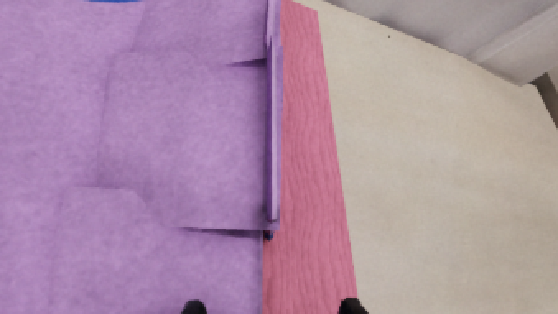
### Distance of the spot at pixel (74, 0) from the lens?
About 6.1 inches.

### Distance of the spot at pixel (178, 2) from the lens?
About 6.7 inches.

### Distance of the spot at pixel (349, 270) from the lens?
About 7.3 inches.

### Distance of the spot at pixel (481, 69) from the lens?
About 25.2 inches.

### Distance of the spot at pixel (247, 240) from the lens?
About 5.2 inches.

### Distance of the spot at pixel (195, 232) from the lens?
About 5.1 inches.

